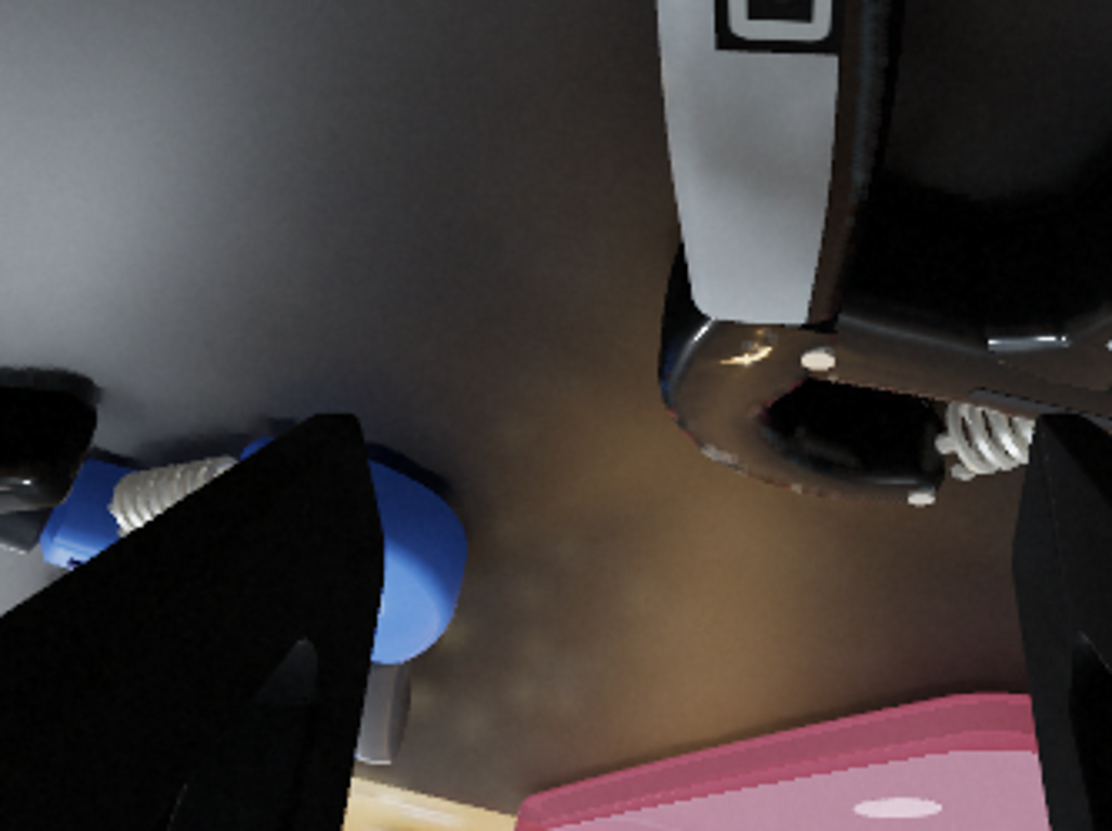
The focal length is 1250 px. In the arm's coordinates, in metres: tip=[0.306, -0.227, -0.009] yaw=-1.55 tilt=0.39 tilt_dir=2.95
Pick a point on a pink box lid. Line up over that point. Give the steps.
Pink box lid: at (960, 792)
Going straight down, the gripper lands at: (743, 61)
Offset right in the image ≈ 0.075 m
Offset up in the image ≈ -0.365 m
Image right, in the arm's axes = (cos(yaw), sin(yaw)) = (cos(-1.55), sin(-1.55)) = (0.021, -1.000)
Image up, in the arm's axes = (-sin(yaw), cos(yaw)) = (1.000, 0.021)
Move = offset right × image right + offset up × image up = 0.075 × (0.021, -1.000) + (-0.365) × (1.000, 0.021) = (-0.363, -0.083) m
Target = tip + move = (0.306, -0.227) + (-0.363, -0.083) = (-0.057, -0.310) m
Length of the move = √((-0.363)² + (-0.083)²) = 0.372 m
Lined up already (within 0.02 m)? 0.372 ≥ 0.02, so no
